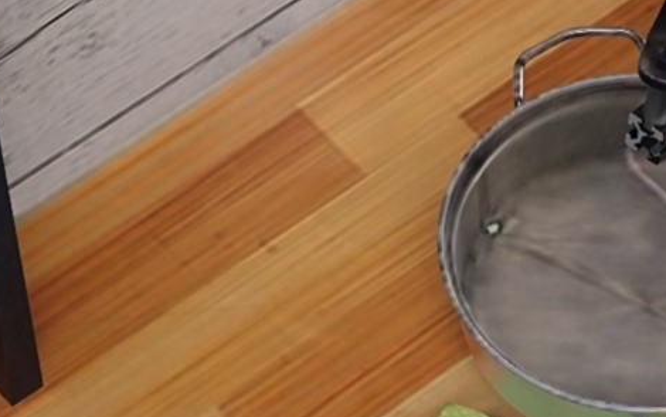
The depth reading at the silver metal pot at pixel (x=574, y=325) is 88 cm.
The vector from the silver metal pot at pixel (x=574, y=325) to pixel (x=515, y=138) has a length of 5 cm.
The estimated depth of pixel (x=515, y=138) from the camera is 88 cm.
